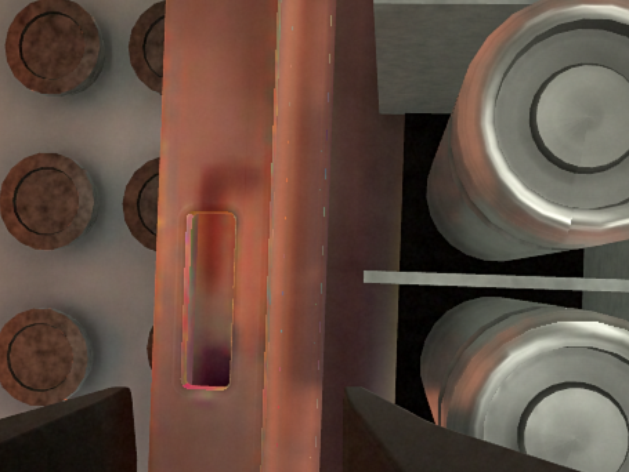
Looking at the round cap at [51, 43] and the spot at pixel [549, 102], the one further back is the round cap at [51, 43].
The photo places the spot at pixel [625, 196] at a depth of four inches.
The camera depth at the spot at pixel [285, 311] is five inches.
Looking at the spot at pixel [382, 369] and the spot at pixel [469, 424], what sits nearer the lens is the spot at pixel [469, 424].
